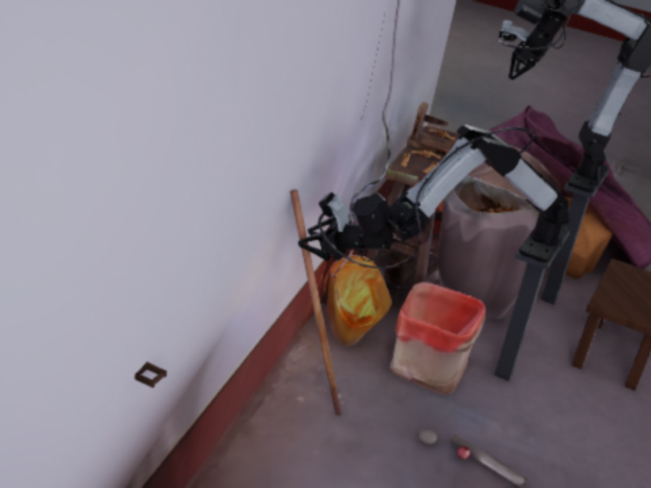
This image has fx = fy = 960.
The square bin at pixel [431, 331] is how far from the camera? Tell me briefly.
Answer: Roughly 2.42 meters from the viewpoint.
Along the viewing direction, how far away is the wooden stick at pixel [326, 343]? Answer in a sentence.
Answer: That's 2.28 meters.
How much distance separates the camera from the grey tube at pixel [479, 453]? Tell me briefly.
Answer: 2.29 meters from the camera.
